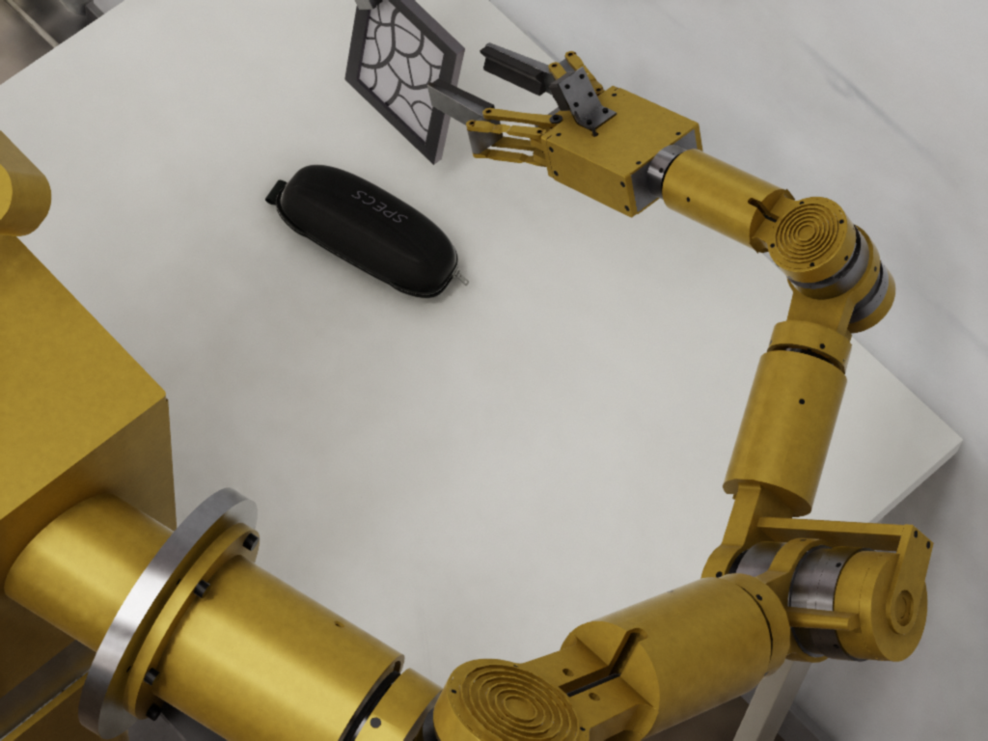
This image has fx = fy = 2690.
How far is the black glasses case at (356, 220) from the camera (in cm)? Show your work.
True size ≈ 17.7 cm
Endpoints: (289, 181), (467, 285)
Size in pixels = √((467 − 289)² + (285 − 181)²) = 206 px
Distance = focal length × true size ÷ size in pixels = 2690 × 17.7 ÷ 206 = 231.1 cm
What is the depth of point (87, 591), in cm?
166.0
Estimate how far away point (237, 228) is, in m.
2.338
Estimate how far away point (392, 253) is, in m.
2.278
